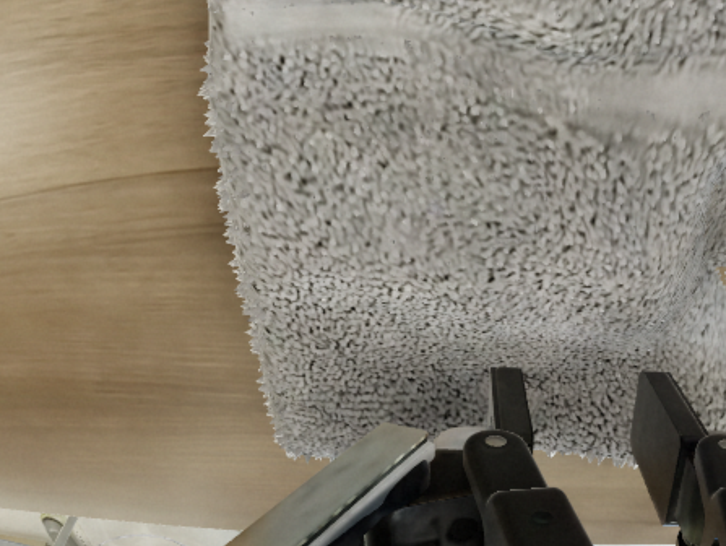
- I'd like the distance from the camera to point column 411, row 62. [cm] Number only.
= 15.1
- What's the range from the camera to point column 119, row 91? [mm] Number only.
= 188
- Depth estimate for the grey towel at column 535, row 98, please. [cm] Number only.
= 15.2
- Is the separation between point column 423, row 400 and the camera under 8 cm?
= No
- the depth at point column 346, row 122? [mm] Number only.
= 161
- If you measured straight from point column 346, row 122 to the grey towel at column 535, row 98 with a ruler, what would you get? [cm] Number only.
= 4.3
